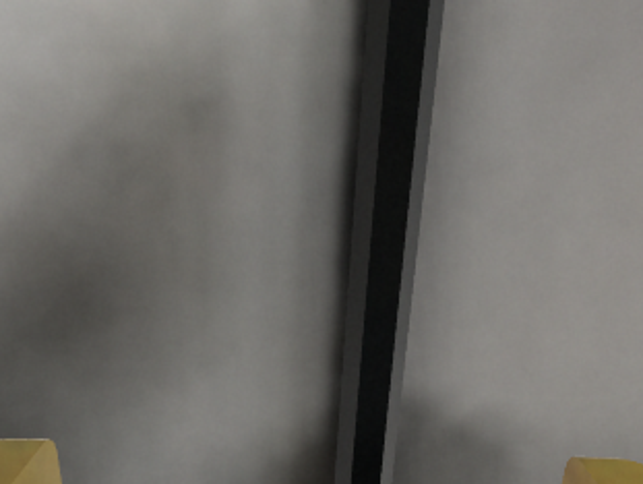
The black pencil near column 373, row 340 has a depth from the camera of 4.5 inches.
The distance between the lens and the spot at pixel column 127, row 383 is 5.0 inches.
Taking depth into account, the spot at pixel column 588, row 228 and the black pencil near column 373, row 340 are 1.1 inches apart.
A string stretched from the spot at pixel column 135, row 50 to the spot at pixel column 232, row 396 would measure 1.8 inches.
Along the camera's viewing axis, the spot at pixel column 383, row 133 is 4.0 inches out.
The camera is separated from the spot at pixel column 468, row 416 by 5.1 inches.
